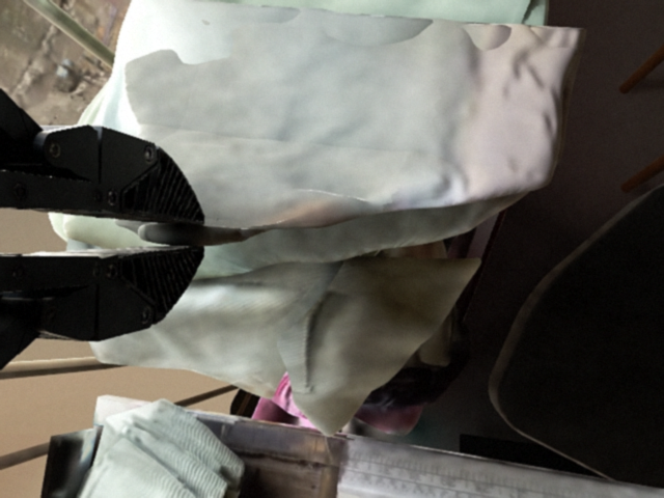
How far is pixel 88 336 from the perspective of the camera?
118 mm

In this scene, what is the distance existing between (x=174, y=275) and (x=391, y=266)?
0.131 m

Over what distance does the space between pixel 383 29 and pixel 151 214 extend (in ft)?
0.630

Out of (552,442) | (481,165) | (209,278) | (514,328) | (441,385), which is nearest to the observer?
(481,165)

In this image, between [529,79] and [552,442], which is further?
[552,442]

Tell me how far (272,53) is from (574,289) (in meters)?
0.742

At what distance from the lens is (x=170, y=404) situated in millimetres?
384

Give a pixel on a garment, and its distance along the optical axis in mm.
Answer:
(356, 312), 258 mm

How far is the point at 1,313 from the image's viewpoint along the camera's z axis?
101mm

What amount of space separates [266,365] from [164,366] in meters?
0.076

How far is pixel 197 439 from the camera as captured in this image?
359mm

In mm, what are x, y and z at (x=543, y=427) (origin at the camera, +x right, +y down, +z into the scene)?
(381, 323, 763)

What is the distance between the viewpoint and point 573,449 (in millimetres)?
747

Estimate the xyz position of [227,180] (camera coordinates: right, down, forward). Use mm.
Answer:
(-55, -36, 223)

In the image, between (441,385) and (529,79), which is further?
(441,385)

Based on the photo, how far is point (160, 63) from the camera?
11.47 inches

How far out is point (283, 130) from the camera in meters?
0.253

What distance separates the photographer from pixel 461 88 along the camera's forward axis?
0.234 meters
